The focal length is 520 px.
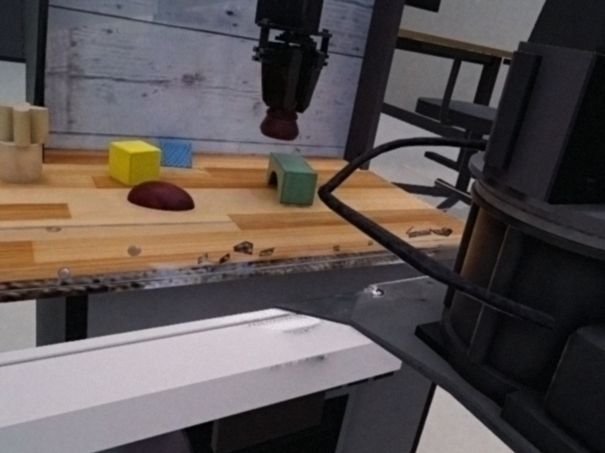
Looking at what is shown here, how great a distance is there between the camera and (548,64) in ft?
0.527

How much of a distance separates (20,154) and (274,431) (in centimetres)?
28.5

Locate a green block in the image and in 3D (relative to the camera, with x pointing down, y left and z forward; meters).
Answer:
(294, 167), at (-0.051, 0.006, 0.451)

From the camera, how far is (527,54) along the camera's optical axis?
163 millimetres

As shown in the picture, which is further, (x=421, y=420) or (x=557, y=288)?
(x=421, y=420)

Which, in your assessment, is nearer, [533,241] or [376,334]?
[533,241]

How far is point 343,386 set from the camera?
0.437m

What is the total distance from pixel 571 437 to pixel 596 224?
0.072 meters

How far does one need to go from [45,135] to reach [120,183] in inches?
2.54

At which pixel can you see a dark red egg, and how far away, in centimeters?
(163,199), 39.2 centimeters

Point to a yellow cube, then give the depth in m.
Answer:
(132,160), 0.421 m

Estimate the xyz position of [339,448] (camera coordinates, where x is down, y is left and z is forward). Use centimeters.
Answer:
(20.0, -3.4, 46.8)

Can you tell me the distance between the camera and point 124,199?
400 mm

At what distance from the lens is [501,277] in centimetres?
18.9

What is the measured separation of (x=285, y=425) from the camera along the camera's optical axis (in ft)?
0.747

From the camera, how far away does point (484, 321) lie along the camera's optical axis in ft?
0.645

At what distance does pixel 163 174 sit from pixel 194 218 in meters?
0.101

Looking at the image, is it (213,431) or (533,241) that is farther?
(213,431)

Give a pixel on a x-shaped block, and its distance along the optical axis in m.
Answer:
(16, 127), 0.375 m

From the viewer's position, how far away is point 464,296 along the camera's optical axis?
21.6cm

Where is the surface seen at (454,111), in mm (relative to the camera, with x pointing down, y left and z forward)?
(-433, -574, 1935)

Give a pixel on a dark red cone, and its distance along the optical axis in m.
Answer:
(280,129), 0.437 m

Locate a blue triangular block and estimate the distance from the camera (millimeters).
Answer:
(181, 149), 504 millimeters
